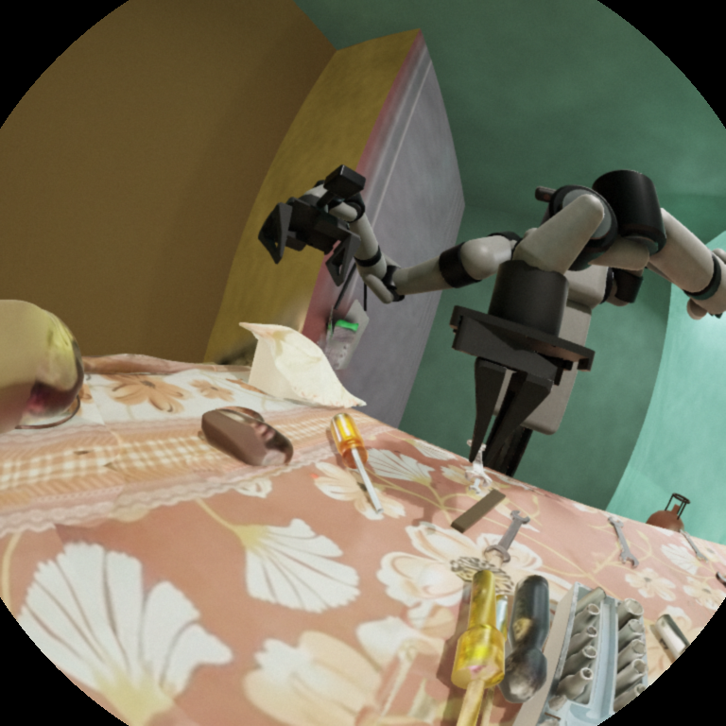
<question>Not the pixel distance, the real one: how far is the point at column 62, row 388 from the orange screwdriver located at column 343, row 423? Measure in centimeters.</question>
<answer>Roughly 26.6cm in a straight line.</answer>
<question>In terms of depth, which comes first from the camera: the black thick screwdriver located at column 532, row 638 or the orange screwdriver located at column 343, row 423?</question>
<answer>The black thick screwdriver, I think.</answer>
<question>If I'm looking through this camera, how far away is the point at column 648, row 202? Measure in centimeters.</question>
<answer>The camera is 12.5cm from the point at column 648, row 202.</answer>
